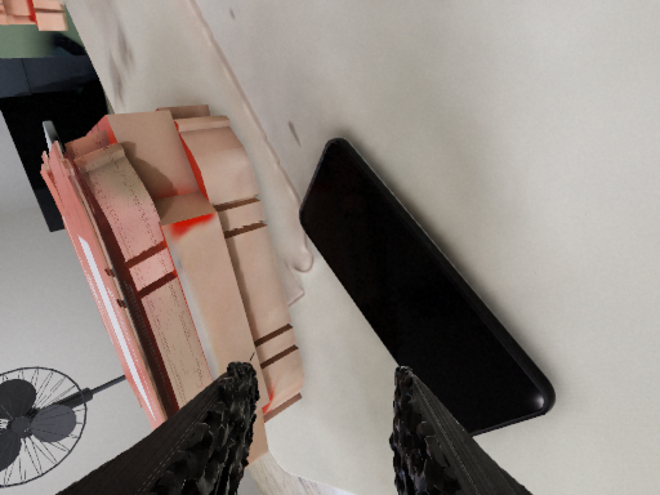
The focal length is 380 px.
Give the depth of the black phone at pixel 456,325 relative to the camera. Tell me briefly.
=> Estimated at 17.8 centimeters.
Pick the farther one: pixel 402,94 or the flattened box at pixel 151,389. Tell me briefly.
=> The flattened box at pixel 151,389 is farther.
Say which is more distant from the camera: pixel 410,312 or pixel 411,402. Tell me briefly.
=> I think pixel 410,312.
What's the range from the camera to pixel 298,163? Tell me briefly.
=> Around 25.2 centimeters.
What's the range from the camera to pixel 486,427? Tell me briefly.
=> Roughly 18.3 centimeters from the viewpoint.
Of pixel 634,18 and pixel 562,262, which one is farther from the camera? Tell me briefly.
=> Probably pixel 562,262.
How far apart are pixel 486,427 and the black phone at pixel 456,325 in real space, point to point? Tell me briefly.
=> I get 5.3 centimeters.
